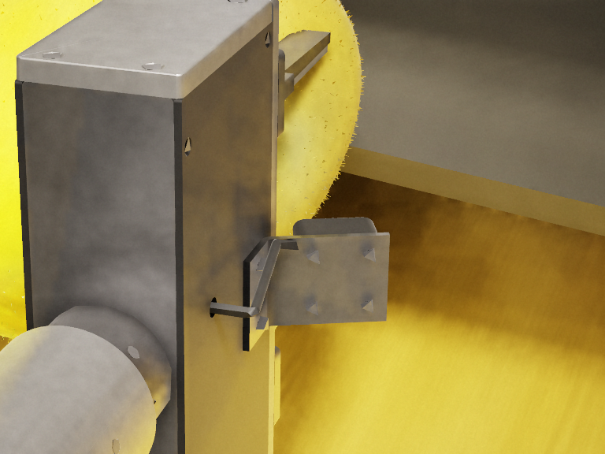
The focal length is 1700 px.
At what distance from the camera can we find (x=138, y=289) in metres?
0.419

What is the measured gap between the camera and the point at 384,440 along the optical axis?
28.71 inches

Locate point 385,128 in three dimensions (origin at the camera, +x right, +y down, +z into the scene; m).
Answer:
(0.034, -0.040, 0.692)

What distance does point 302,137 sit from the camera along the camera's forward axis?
21.99 inches

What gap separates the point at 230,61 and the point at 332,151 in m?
0.151

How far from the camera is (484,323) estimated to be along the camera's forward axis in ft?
2.553

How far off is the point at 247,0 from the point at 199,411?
0.362 ft

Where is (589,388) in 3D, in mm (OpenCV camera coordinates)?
(126, 71, 744)

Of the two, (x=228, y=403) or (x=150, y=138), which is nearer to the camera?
(x=150, y=138)

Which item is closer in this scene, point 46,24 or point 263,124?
point 263,124

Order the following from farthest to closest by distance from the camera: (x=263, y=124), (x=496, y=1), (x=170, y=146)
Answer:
(x=496, y=1), (x=263, y=124), (x=170, y=146)

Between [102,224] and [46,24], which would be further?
[46,24]

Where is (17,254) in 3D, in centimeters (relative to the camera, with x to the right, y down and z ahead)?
(-8.7, 0.8, 51.8)

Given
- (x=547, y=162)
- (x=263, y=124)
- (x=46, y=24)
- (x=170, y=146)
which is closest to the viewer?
(x=170, y=146)

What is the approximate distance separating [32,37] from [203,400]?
0.502 feet

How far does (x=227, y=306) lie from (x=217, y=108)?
0.052 meters

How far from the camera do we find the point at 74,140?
0.409m

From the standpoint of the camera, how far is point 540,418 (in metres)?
0.733

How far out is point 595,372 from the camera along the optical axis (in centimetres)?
75.1

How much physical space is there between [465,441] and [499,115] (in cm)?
14.1

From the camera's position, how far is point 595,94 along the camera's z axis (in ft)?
2.299

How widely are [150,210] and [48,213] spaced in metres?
0.027

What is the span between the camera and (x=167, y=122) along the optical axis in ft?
1.312
